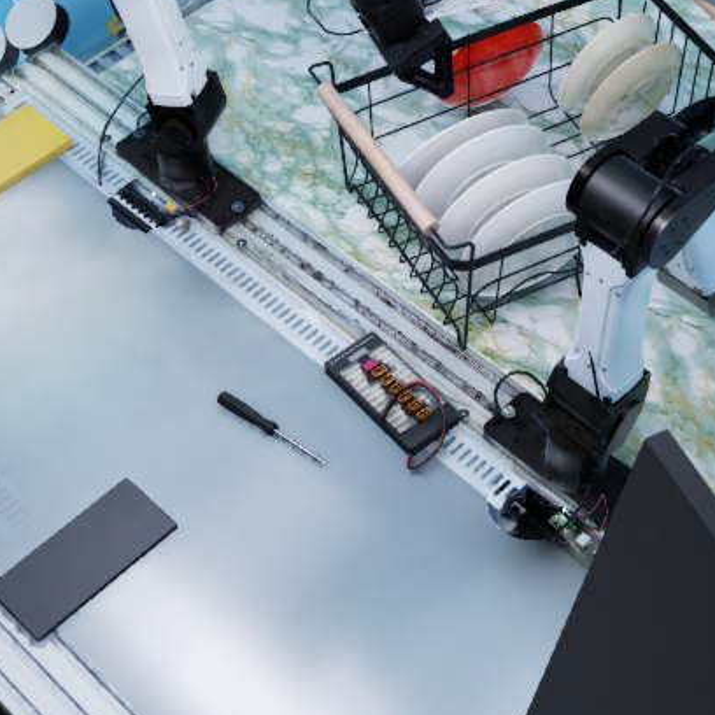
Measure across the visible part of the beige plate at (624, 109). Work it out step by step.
Real size ≈ 15.1 cm
Opposite edges: (581, 136), (681, 51)
Size in the image = √((681 - 581)² + (136 - 51)²) = 131 px
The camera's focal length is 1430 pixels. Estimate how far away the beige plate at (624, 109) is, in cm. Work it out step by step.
Depth = focal length × real size / size in the image = 1430 × 15.1 / 131 = 164.8 cm
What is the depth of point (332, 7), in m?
1.935
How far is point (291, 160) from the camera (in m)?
1.762
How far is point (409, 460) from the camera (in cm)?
148.0
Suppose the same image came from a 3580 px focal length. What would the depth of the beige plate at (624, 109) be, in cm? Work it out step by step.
Depth = focal length × real size / size in the image = 3580 × 15.1 / 131 = 412.7 cm
